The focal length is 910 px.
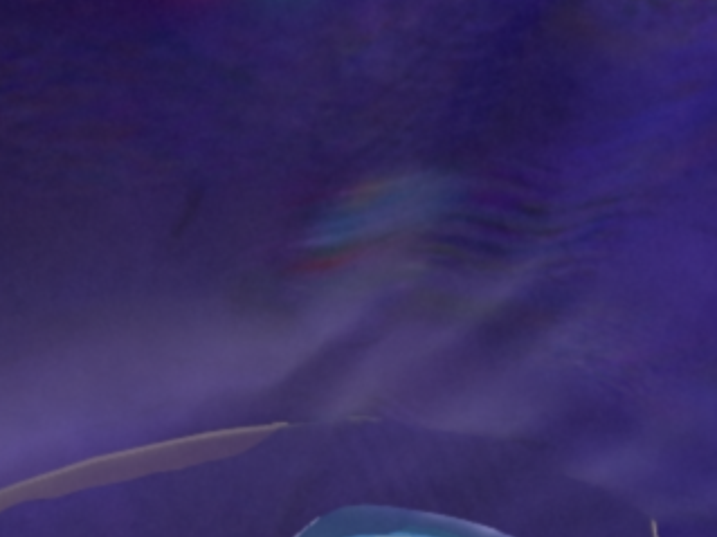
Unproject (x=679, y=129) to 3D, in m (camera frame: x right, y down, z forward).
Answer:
(0.022, -0.009, 0.061)

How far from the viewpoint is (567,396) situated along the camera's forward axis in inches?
3.86

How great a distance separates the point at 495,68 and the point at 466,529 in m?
0.055

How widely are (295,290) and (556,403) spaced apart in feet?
0.126

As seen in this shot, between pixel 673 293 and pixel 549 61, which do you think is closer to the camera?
pixel 549 61

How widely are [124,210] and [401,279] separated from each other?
0.027 m

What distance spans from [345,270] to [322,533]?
0.074 ft

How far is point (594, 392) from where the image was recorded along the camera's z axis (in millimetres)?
95

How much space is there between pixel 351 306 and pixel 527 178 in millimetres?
24

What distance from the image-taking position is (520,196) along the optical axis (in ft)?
0.222

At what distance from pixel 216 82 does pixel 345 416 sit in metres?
0.068

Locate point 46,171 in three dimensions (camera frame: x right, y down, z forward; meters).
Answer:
(-0.019, -0.006, 0.055)

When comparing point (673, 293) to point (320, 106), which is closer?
point (320, 106)

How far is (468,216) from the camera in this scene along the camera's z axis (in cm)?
7.1

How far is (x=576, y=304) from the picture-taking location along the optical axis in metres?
0.081

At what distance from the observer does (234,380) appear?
3.93 inches

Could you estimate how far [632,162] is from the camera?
2.53 inches

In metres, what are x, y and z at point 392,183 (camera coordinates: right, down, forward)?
(0.002, -0.006, 0.064)

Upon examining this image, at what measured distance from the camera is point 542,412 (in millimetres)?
103

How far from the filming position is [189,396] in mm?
102
